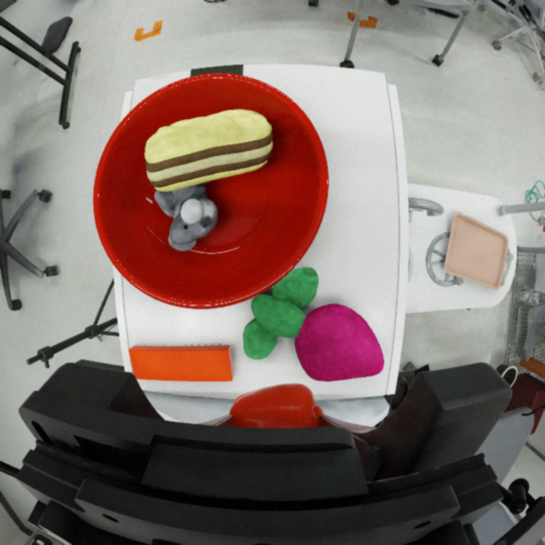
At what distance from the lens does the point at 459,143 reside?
97.0 centimetres

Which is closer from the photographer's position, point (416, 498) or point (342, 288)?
point (416, 498)

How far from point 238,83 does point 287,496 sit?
7.97 inches

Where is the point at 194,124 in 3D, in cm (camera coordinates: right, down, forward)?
(-4.8, -9.0, 15.0)

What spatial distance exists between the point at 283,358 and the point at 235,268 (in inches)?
3.35

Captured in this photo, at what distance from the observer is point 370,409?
21.7 centimetres

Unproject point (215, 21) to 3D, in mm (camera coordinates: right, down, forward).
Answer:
(-273, -1191, 931)

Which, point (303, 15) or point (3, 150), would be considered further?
point (3, 150)

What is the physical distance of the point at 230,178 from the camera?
0.684 feet

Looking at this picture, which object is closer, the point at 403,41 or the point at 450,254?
the point at 450,254

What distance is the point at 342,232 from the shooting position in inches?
8.41

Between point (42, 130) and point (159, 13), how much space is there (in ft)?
2.87

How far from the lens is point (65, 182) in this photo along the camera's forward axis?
3.345ft

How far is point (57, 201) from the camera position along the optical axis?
3.376 feet

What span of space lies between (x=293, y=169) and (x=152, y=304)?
158 mm

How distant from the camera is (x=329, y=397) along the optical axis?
22.8 centimetres

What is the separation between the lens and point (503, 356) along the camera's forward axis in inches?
41.81

